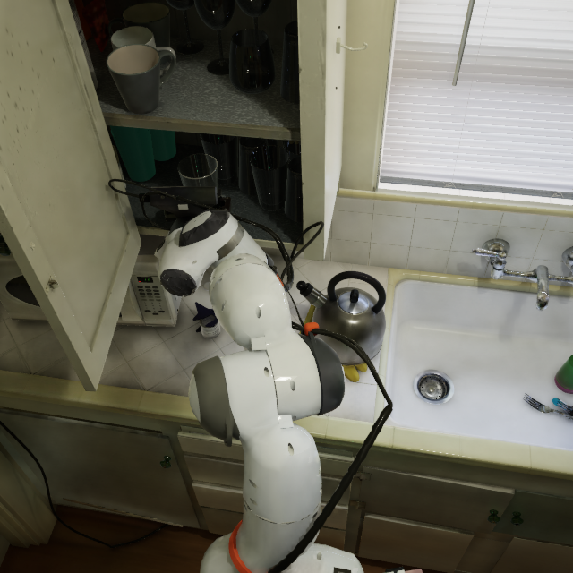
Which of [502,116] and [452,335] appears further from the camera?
[452,335]

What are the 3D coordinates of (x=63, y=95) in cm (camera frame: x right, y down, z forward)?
(-36.5, -31.3, 105.6)

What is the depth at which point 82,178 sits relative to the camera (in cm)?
114.8

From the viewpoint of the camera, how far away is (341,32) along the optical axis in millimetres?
1252

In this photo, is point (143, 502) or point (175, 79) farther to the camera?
point (143, 502)

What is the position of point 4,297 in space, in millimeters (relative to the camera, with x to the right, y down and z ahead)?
(-735, 29, 1681)

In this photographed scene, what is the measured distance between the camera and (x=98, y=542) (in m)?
2.200

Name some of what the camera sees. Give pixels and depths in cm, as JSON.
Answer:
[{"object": "stemless wine glass", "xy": [245, 62], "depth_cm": 121.5}, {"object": "silver kettle", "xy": [327, 312], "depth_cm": 159.3}, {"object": "grey mug", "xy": [137, 63], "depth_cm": 123.8}, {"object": "base cabinet door", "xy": [67, 459], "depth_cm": 193.5}, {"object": "large wine glass", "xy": [209, 12], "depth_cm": 122.0}]

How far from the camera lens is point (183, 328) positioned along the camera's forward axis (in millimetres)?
1742

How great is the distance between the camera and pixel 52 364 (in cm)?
167.7

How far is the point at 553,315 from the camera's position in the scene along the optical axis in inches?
72.17

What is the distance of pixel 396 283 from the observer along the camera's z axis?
184.5 cm

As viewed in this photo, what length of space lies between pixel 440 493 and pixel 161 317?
0.852m

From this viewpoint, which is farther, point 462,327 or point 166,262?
point 462,327

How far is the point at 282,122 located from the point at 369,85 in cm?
32.6

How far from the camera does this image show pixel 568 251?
5.531 feet

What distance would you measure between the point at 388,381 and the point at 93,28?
106.6cm

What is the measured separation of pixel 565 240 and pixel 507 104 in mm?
442
